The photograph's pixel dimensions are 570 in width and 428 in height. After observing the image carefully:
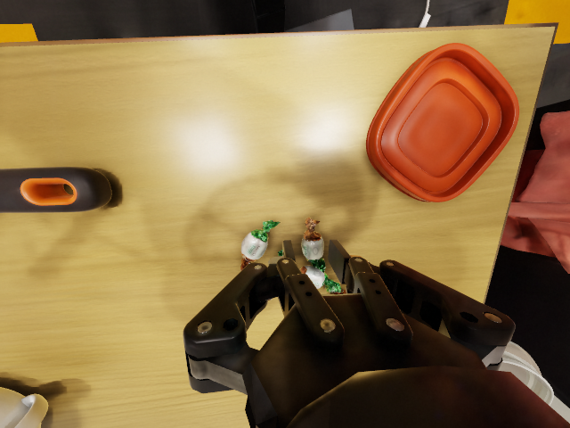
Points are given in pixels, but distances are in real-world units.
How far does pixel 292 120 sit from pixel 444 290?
15.6 cm

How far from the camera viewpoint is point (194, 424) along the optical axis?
0.831 ft

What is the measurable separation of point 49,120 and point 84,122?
0.086 feet

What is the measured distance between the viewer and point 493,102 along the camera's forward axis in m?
0.161

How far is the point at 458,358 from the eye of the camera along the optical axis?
6.5 cm

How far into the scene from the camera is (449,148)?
0.558 ft

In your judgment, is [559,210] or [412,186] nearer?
[412,186]

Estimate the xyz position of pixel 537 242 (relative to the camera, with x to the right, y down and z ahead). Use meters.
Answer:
(0.428, 0.048, 0.319)

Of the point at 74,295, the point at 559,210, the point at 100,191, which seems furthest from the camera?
the point at 559,210

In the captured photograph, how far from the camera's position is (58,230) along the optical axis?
0.175 meters

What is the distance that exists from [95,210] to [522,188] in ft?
2.042

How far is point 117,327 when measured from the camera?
0.207 meters

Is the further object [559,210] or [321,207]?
[559,210]

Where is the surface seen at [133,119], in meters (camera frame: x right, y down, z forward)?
(-0.125, -0.078, 0.155)

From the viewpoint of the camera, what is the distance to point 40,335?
20.4 centimetres

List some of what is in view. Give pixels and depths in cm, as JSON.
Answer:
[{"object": "brush", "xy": [28, 197], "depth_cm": 14.1}, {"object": "wrapped sweet", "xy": [310, 247], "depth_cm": 17.7}]

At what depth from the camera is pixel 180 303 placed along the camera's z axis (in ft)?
0.667

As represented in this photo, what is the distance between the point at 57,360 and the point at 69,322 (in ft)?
0.192
